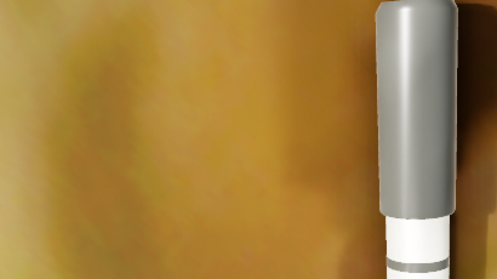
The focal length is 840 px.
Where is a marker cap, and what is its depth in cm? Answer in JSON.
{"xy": [420, 135], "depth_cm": 15.8}
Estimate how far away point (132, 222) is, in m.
0.182
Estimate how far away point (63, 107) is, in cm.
17.7
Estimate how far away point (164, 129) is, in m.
0.177
